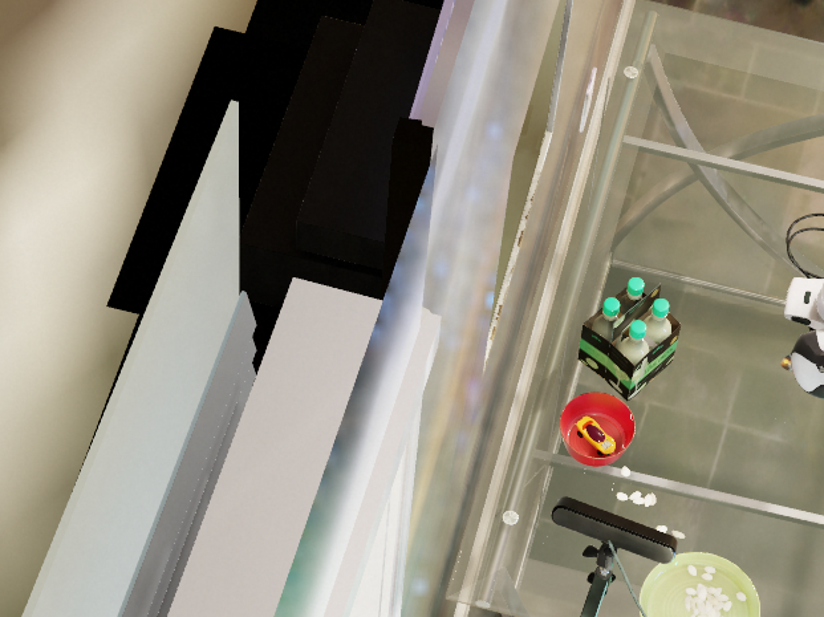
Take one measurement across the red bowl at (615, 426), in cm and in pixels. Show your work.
True size: about 12.0 cm
Opposite edges: (569, 454), (622, 401)
Apparent size = sqrt((622 - 569)^2 + (454 - 401)^2) = 75 px
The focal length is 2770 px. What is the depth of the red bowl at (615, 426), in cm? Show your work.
Distance from the camera = focal length * true size / apparent size = 2770 * 12.0 / 75 = 443.2 cm
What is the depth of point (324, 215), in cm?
393.1
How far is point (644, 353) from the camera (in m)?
4.341
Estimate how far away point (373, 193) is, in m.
3.963
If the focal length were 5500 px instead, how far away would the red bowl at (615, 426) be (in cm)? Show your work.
Distance from the camera = focal length * true size / apparent size = 5500 * 12.0 / 75 = 880.0 cm
